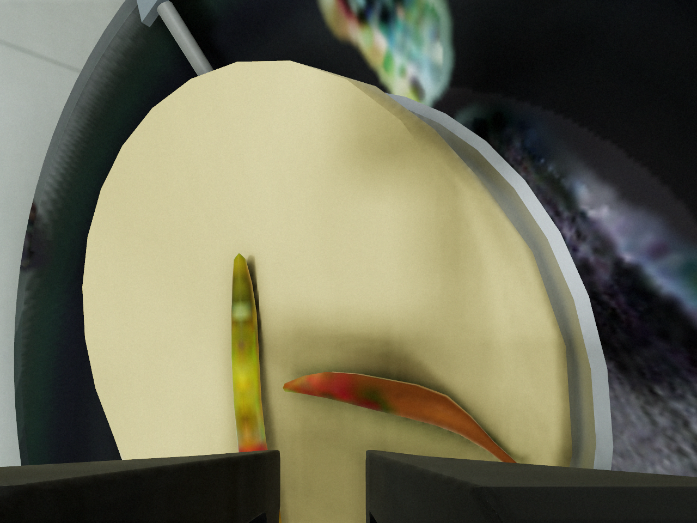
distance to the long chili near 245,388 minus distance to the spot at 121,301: -0.038 meters
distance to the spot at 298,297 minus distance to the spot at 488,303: 0.022 meters
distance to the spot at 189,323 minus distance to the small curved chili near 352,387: 0.034 meters
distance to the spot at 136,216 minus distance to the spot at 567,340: 0.043 meters
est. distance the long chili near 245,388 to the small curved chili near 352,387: 0.030 meters
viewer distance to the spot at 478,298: 0.090 meters
